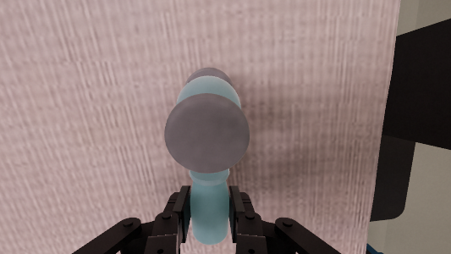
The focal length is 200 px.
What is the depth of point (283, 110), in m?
0.171
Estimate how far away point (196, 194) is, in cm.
12.8
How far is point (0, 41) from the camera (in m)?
0.155
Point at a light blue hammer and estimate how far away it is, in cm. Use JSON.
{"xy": [208, 125], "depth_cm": 7.2}
